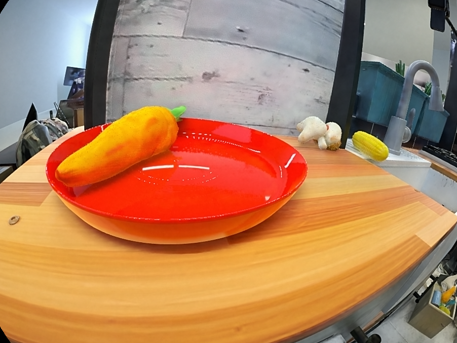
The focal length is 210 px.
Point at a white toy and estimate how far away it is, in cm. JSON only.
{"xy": [320, 132], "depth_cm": 25.8}
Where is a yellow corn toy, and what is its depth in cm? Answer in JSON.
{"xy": [380, 150], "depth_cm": 24.7}
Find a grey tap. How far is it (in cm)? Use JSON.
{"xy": [435, 97], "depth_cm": 30.3}
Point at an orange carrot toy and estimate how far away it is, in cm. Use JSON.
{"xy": [155, 129], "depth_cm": 12.8}
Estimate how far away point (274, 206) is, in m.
0.086
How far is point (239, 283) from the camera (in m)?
0.066
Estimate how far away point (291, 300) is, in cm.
6.2
